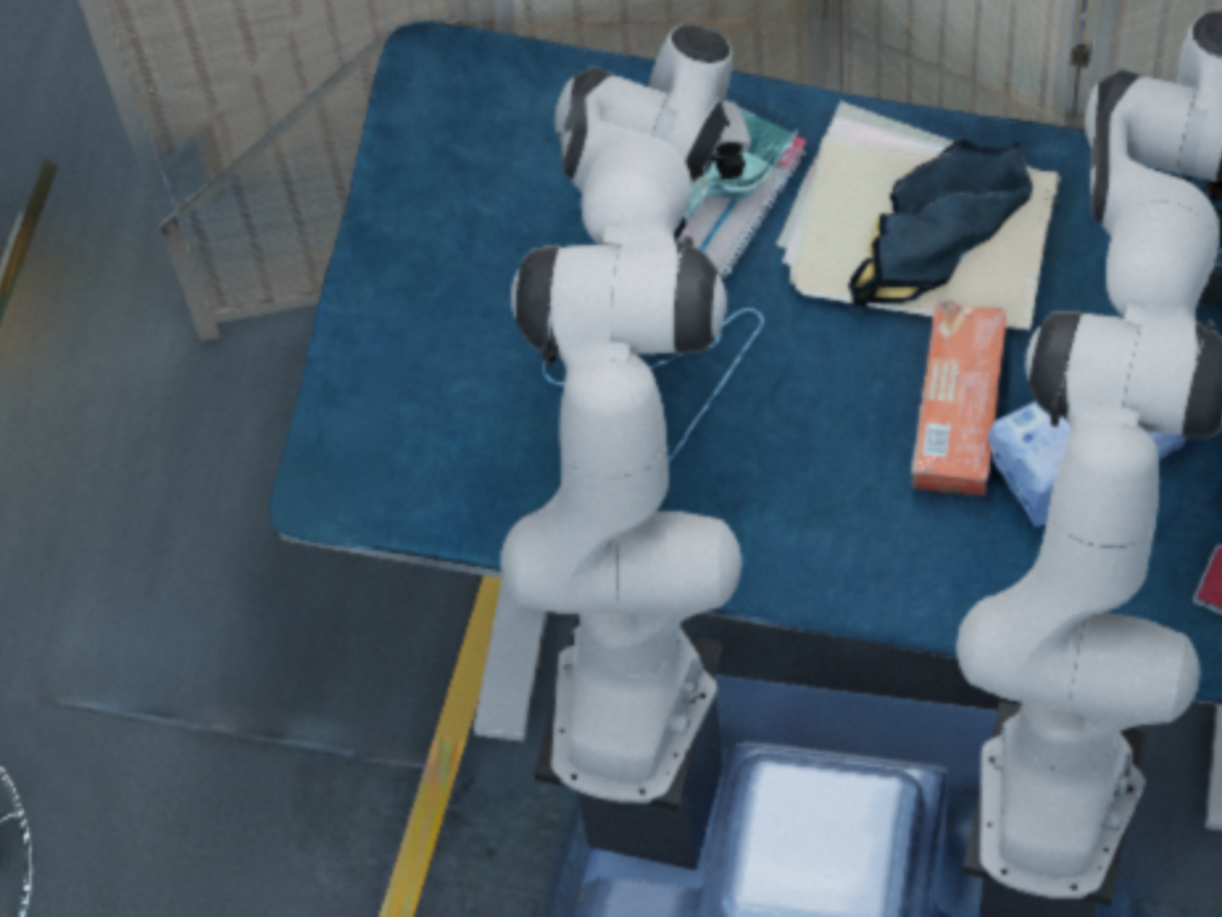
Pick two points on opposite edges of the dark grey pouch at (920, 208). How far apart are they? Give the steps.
Actual span ≈ 12.3 cm
Edges: (895, 184), (966, 253)
Span in pixels = √((966 − 895)² + (253 − 184)²) = 99 px
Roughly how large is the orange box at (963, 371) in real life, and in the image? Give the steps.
Actual span ≈ 23.3 cm
Edges: (946, 492), (973, 306)
Span in pixels = √((973 − 946)² + (492 − 306)²) = 188 px
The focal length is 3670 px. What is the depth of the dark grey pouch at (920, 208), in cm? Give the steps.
Depth = focal length × actual span / span in pixels = 3670 × 12.3 / 99 = 456.0 cm
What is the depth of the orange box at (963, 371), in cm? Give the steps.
Depth = focal length × actual span / span in pixels = 3670 × 23.3 / 188 = 454.8 cm
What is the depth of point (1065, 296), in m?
4.479
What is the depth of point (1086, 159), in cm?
456.6
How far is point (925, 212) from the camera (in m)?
4.465
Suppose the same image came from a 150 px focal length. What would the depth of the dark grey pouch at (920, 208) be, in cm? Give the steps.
Depth = focal length × actual span / span in pixels = 150 × 12.3 / 99 = 18.6 cm
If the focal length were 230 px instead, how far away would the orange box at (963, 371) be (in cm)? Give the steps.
Depth = focal length × actual span / span in pixels = 230 × 23.3 / 188 = 28.5 cm
